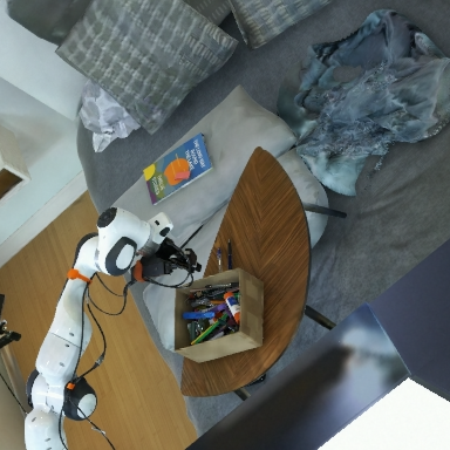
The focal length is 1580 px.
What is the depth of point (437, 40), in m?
5.02
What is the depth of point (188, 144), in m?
5.20
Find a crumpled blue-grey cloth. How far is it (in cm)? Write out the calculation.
Location: (349, 114)
Endpoints: (296, 147), (433, 43)
Apparent span = sqrt((433 - 296)**2 + (147 - 43)**2) = 172 px
Real span ~ 54.3 cm
Depth = focal length * real span / apparent span = 1580 * 54.3 / 172 = 498.8 cm
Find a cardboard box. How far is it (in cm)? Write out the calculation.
Location: (251, 312)
Endpoints: (174, 315), (263, 315)
Apparent span = 263 - 174 = 89 px
Real span ~ 26.2 cm
Depth = focal length * real span / apparent span = 1580 * 26.2 / 89 = 465.1 cm
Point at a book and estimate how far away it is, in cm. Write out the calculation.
Location: (165, 170)
Endpoints: (147, 186), (207, 151)
Apparent span = sqrt((207 - 147)**2 + (186 - 151)**2) = 69 px
Real span ~ 23.9 cm
Depth = focal length * real span / apparent span = 1580 * 23.9 / 69 = 547.3 cm
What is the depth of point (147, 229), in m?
4.31
